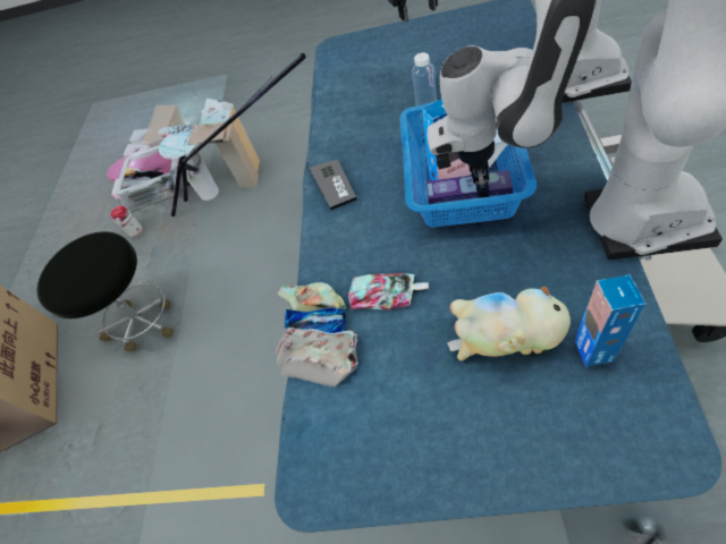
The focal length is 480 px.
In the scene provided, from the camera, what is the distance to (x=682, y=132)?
66.6 centimetres

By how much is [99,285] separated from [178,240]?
2.252 ft

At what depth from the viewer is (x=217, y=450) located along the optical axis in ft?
5.52

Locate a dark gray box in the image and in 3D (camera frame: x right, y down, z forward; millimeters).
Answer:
(343, 194), at (-49, -193, 1202)

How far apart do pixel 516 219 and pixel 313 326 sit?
0.50 metres

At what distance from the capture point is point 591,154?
3.720 feet

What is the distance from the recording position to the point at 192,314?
204.2 centimetres

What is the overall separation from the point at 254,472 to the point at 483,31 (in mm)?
1604

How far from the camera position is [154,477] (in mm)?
1670

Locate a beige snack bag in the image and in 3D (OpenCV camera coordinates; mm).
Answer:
[303,358], at (-116, 169, 939)

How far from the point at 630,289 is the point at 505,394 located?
0.924 feet

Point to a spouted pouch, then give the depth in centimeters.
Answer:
(365, 294), 101.2 centimeters

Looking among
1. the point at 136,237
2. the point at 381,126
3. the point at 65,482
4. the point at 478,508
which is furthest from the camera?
the point at 136,237

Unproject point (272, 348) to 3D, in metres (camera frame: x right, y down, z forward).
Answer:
(-0.349, 0.297, 1.871)

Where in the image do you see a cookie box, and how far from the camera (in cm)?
[599, 336], 75.9 cm

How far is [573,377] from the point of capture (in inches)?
33.49

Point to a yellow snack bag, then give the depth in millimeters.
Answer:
(301, 303), 1028 millimeters

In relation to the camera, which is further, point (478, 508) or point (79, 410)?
point (79, 410)

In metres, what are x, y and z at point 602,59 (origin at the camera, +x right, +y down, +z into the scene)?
(0.588, -0.522, 1.184)

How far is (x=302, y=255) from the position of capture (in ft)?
3.71

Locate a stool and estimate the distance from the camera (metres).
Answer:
(82,262), 1.734 metres

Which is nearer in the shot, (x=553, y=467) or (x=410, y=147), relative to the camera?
(x=553, y=467)

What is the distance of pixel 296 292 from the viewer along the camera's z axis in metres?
1.05
